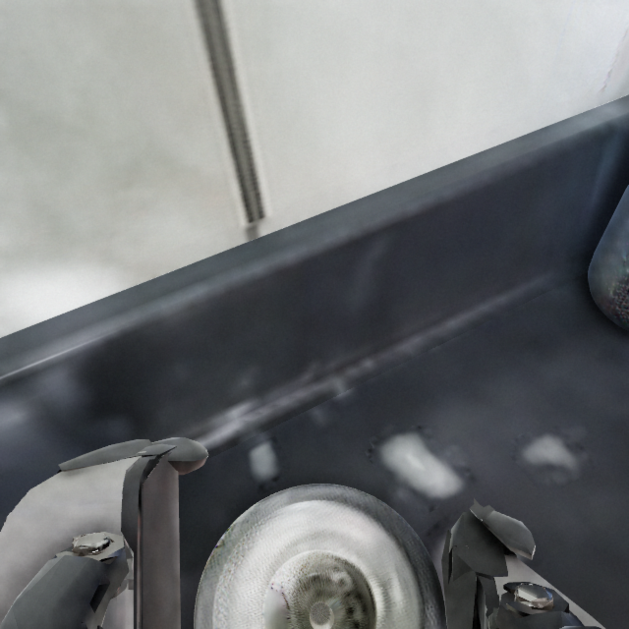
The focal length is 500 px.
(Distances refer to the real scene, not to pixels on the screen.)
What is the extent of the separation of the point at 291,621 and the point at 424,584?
0.03m

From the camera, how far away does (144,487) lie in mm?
85

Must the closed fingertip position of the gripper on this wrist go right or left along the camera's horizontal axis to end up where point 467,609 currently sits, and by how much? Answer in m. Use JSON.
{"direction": "right", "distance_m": 0.027}

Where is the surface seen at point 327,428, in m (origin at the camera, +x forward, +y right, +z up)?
(0.167, 0.004, -0.038)

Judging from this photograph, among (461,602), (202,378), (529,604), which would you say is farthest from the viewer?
(202,378)

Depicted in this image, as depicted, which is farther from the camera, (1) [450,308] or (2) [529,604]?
(1) [450,308]

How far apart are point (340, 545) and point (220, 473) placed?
52mm

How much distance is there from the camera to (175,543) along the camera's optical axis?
3.89 inches

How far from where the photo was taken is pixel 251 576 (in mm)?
119

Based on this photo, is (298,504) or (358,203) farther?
(358,203)

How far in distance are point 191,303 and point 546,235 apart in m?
0.13

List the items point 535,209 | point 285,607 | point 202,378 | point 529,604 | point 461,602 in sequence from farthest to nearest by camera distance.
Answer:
point 535,209, point 202,378, point 285,607, point 461,602, point 529,604

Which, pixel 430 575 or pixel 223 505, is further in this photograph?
pixel 223 505

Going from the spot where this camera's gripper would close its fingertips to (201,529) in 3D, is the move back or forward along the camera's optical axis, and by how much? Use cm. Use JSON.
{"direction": "forward", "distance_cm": 2.6}

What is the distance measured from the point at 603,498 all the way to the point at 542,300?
0.08 m

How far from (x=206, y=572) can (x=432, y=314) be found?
0.11 metres

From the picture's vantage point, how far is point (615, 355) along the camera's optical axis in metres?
0.18

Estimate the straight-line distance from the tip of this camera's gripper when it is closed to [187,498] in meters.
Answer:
0.05

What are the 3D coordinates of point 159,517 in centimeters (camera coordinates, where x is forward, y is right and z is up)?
(9.1, -2.8, -3.7)

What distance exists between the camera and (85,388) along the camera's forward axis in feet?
0.43

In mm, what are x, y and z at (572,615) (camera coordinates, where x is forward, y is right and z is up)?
(65, 34, -39)

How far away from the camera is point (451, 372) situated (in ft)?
0.58

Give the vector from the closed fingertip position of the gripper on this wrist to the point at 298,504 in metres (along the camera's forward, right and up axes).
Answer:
(0.004, -0.005, 0.008)

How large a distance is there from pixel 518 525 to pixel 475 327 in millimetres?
98

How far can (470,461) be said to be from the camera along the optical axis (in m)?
0.16

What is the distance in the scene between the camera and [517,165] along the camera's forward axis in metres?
0.16

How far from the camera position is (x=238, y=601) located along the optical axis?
4.56 inches
